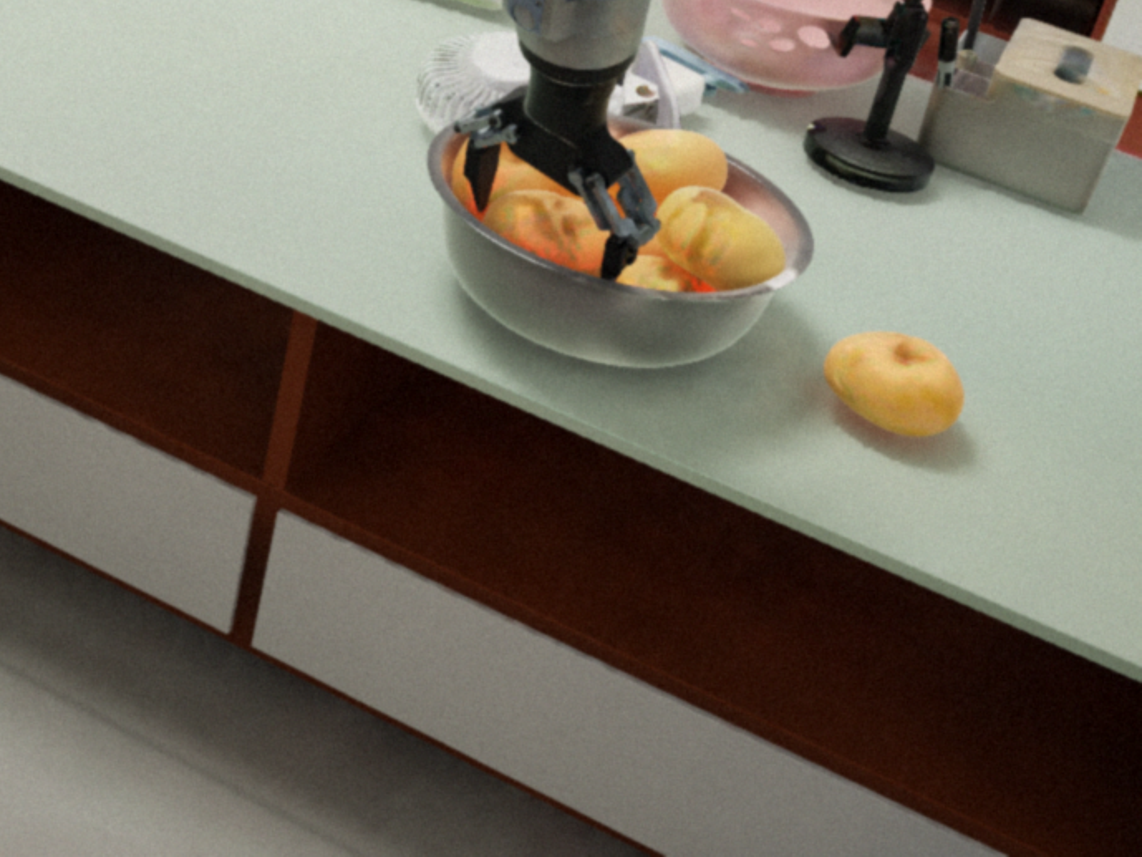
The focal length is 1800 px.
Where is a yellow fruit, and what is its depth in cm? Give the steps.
Position in the image: (930, 393)
Endpoints: (838, 341), (956, 419)
Span in the image = √((956 − 838)² + (419 − 341)²) = 141 px
True span ≈ 9.0 cm
Distance from the camera = focal length × true span / span in the image = 1800 × 9.0 / 141 = 114.9 cm
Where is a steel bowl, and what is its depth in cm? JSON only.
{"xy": [512, 274], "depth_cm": 113.2}
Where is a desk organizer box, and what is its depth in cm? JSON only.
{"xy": [1066, 128], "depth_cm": 153.7}
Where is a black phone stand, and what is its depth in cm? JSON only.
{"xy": [892, 168], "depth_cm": 152.0}
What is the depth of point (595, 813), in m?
1.27
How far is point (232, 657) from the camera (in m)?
1.43
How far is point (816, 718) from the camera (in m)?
1.20
